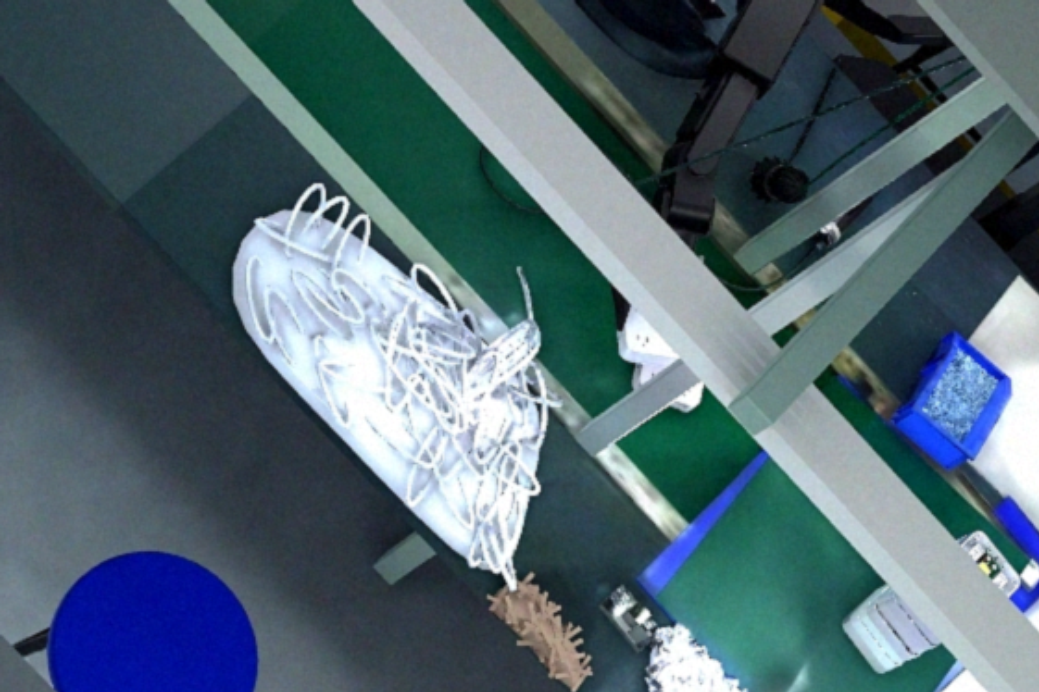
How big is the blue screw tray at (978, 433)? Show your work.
Physical span ≈ 13.5 cm
Edge pixels: (916, 379), (994, 427)
Apparent span = √((994 − 916)² + (427 − 379)²) = 92 px
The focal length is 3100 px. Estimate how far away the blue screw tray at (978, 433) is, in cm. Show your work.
Depth = focal length × physical span / apparent span = 3100 × 13.5 / 92 = 454.9 cm
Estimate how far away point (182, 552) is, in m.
4.57
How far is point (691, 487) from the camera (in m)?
4.18
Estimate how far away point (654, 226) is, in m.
3.03
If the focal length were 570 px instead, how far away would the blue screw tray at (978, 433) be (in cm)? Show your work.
Depth = focal length × physical span / apparent span = 570 × 13.5 / 92 = 83.6 cm
